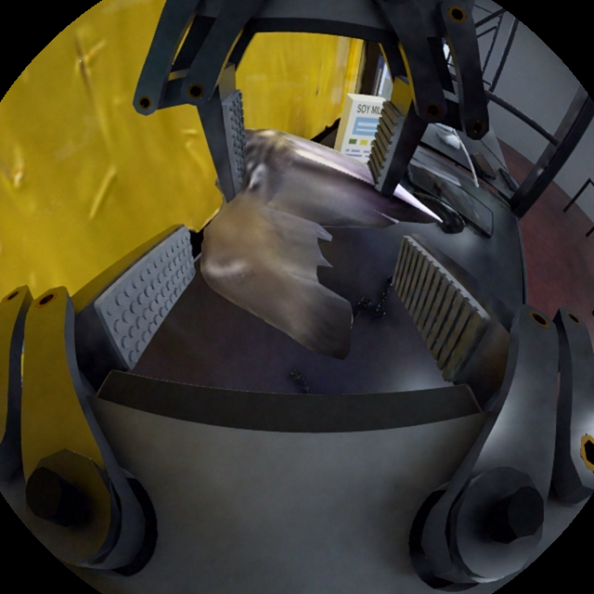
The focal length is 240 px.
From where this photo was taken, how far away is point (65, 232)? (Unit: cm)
Depth: 12.9 cm.
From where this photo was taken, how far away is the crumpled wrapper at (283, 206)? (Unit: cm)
Depth: 9.6 cm.
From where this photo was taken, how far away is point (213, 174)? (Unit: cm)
Depth: 25.5 cm.
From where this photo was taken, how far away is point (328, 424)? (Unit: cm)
Depth: 2.4 cm.
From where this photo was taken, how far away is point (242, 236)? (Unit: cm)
Depth: 9.4 cm.
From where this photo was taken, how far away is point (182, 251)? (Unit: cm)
Depth: 8.3 cm.
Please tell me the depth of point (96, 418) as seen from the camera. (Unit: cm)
It's 2.0 cm away.
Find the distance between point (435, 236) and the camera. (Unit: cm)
I'd estimate 28.2 cm.
